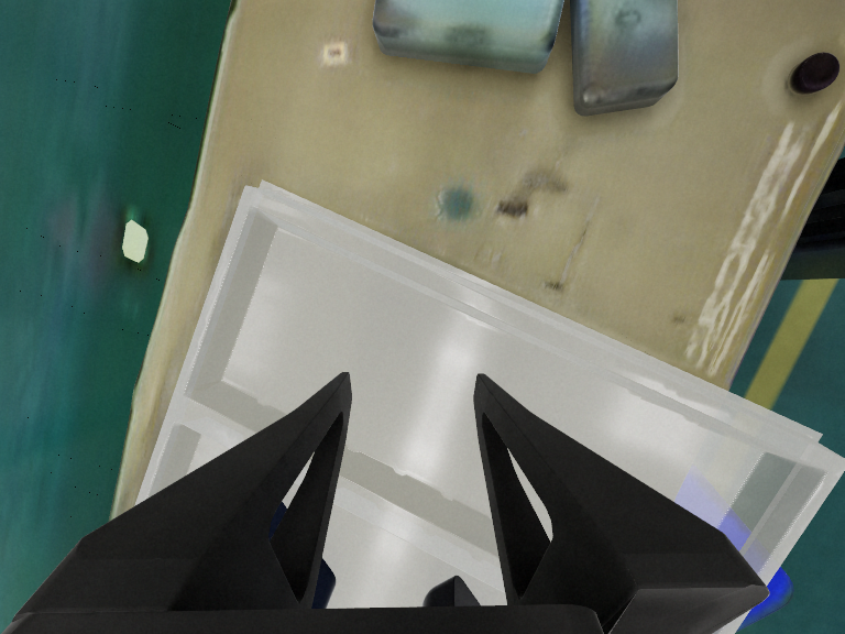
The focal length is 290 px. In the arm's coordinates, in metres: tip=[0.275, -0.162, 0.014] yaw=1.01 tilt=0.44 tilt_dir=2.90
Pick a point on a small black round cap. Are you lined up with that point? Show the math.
Small black round cap: at (811, 72)
Spot straight below the gripper: (425, 357)
Gap right in the picture ≈ 0.167 m
Gap up in the picture ≈ 0.135 m
Picture right, in the arm's axes = (cos(yaw), sin(yaw)) = (cos(1.01), sin(1.01)) = (0.532, 0.847)
Picture up, in the arm's axes = (-sin(yaw), cos(yaw)) = (-0.847, 0.532)
Move = gap right · picture right + gap up · picture up = 0.167 · (0.532, 0.847) + 0.135 · (-0.847, 0.532) = (-0.026, 0.213) m
New position = tip + move = (0.275, -0.162) + (-0.026, 0.213) = (0.249, 0.051) m
Distance to move = √((-0.026)² + 0.213²) = 0.215 m
Lined up (within 0.02 m)? 0.215 ≥ 0.02, so no
